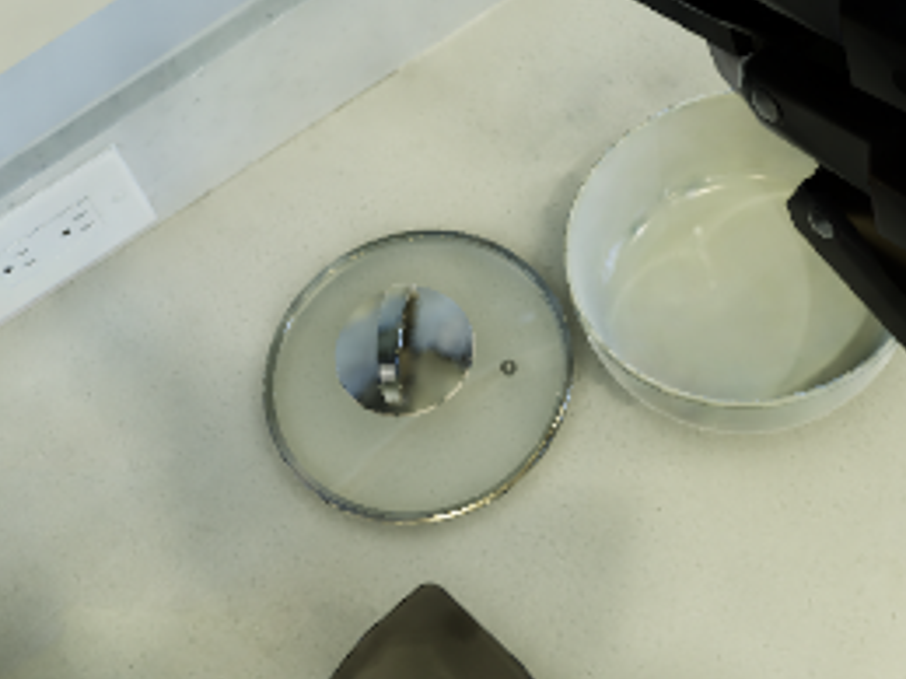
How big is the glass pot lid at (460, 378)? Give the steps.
True size ≈ 17.2 cm
Endpoints: (262, 378), (573, 378)
Size in the image = 573 - 262 = 311 px
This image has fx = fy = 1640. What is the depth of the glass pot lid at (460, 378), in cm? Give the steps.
Distance = focal length · true size / size in the image = 1640 · 17.2 / 311 = 90.7 cm
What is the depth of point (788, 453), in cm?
84.6
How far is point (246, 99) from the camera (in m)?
0.932
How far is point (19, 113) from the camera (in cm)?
88.0
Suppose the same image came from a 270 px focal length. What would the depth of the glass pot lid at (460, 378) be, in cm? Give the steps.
Distance = focal length · true size / size in the image = 270 · 17.2 / 311 = 14.9 cm
